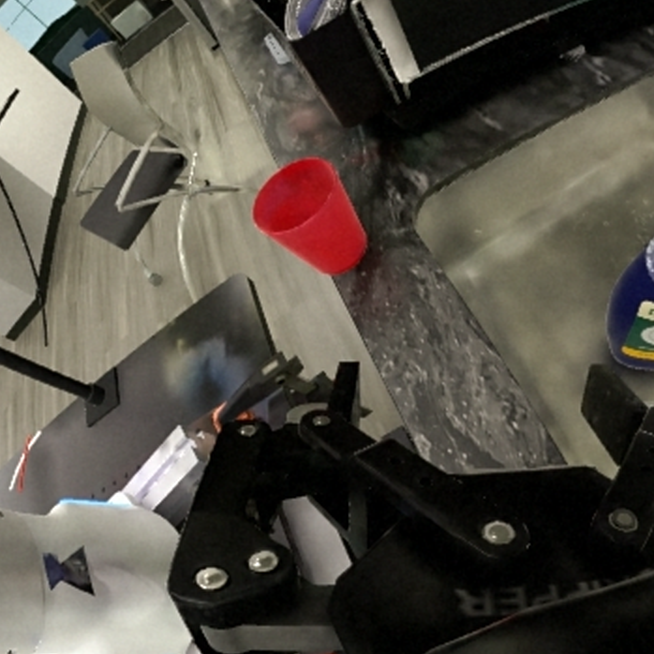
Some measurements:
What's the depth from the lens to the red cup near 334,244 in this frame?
0.353 metres
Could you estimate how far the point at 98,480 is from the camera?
0.511 metres
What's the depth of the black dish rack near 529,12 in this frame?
0.322 metres
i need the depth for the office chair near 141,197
1.400 metres
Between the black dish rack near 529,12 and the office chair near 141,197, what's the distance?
1.368 metres
